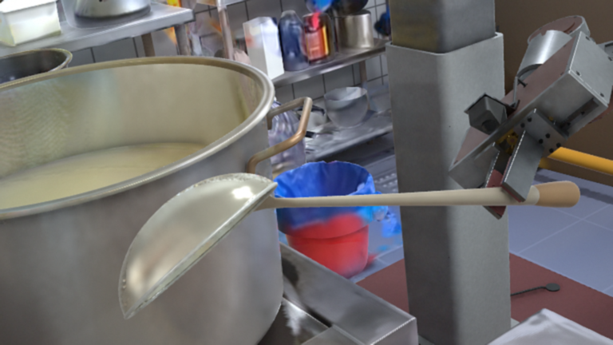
I'm wondering how far pixel 399,34 is from the large steel ladle at 164,236. Give it in cm. Just the number.
92.0

I'm wondering how far pixel 40,291 is from pixel 416,267. Give it in cm. Just the number.
94.0

I'm wondering how far pixel 348,209 is from pixel 476,247. Give it in cm. Just the number.
88.1

I'm wondering how far pixel 397,311 is from pixel 18,232. Give it in cm. Just the number.
35.5

Estimate the camera's range to pixel 476,247. Give it in cm. Just the number.
132.0

please estimate depth for pixel 348,209
Give it in cm. Just the number.
218.4

Can you tell how far the large steel ladle at 164,236 is from the camera, in cm? Just the number.
38.0

At what distance from the camera does pixel 416,267 appear, in cm? Just the number.
139.5

